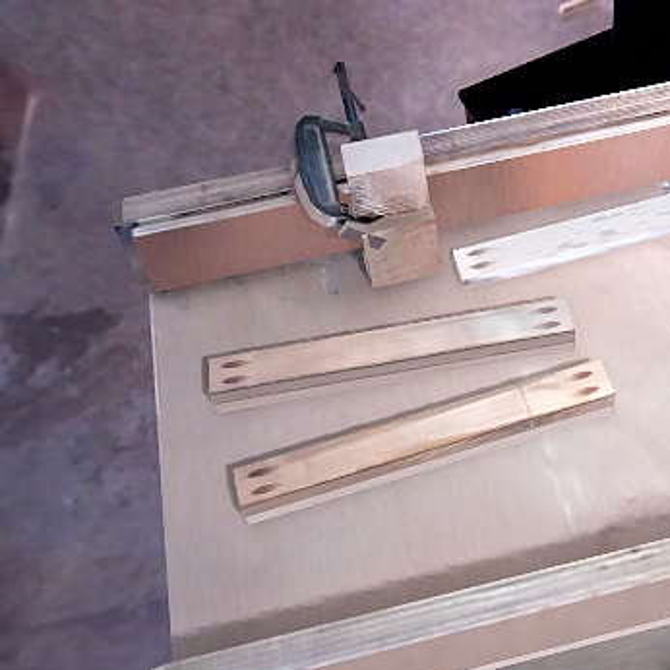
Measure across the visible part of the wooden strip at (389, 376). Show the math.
True size ≈ 38.5 cm
Edges: (217, 407), (574, 344)
Apparent size = √((574 − 217)² + (407 − 344)²) = 363 px
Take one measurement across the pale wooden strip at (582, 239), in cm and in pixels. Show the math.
True size ≈ 4.8 cm
Edges: (577, 218), (587, 257)
Apparent size = √((587 − 577)² + (257 − 218)²) = 40 px
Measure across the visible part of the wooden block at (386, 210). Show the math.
True size ≈ 8.0 cm
Edges: (356, 216), (429, 202)
Apparent size = √((429 − 356)² + (216 − 202)²) = 74 px
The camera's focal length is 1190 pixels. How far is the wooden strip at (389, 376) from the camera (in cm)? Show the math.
Distance = focal length × true size / apparent size = 1190 × 38.5 / 363 = 126.2 cm
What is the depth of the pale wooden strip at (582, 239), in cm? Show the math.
Distance = focal length × true size / apparent size = 1190 × 4.8 / 40 = 142.8 cm
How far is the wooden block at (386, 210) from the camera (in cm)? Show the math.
Distance = focal length × true size / apparent size = 1190 × 8.0 / 74 = 128.6 cm
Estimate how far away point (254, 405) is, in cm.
126.8
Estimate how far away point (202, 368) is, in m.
1.30
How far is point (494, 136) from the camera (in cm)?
134.8
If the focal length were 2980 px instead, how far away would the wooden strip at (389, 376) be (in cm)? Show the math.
Distance = focal length × true size / apparent size = 2980 × 38.5 / 363 = 316.1 cm
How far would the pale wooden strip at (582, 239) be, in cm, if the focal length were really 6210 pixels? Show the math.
Distance = focal length × true size / apparent size = 6210 × 4.8 / 40 = 745.2 cm
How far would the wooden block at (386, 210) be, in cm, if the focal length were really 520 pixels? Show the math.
Distance = focal length × true size / apparent size = 520 × 8.0 / 74 = 56.2 cm
